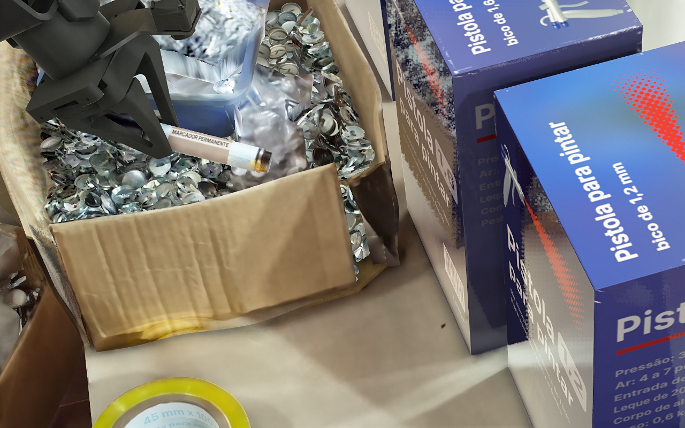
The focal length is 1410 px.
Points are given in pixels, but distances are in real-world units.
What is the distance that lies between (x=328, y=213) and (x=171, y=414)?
18.9cm

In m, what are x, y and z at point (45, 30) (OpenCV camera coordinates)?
(-0.200, -0.124, 0.954)

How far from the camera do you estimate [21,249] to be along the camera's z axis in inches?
53.56

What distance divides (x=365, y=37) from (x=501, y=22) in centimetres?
43.6

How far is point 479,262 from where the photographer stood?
1.009 meters

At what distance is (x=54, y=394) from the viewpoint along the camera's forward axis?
4.378 ft

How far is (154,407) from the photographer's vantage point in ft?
3.398

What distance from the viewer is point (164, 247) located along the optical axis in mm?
1053

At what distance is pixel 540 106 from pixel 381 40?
1.375 feet

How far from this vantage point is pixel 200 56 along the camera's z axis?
1.139 meters

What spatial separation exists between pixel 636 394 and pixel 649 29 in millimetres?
424

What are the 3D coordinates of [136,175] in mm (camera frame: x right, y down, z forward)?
(-173, -33, 1188)

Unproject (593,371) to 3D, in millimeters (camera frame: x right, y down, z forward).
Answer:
(143, 90, 804)

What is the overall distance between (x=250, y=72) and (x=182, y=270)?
6.95 inches

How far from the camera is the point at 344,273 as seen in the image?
1107mm

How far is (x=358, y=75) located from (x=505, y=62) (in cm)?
28.4

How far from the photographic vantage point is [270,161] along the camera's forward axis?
3.419ft

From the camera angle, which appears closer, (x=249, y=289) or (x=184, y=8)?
(x=184, y=8)

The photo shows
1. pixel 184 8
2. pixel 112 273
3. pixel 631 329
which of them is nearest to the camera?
pixel 631 329

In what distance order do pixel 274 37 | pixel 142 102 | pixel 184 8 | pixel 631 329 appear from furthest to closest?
pixel 274 37 → pixel 142 102 → pixel 184 8 → pixel 631 329

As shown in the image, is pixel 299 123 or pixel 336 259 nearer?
pixel 336 259

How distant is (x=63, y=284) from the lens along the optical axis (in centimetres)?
113.5
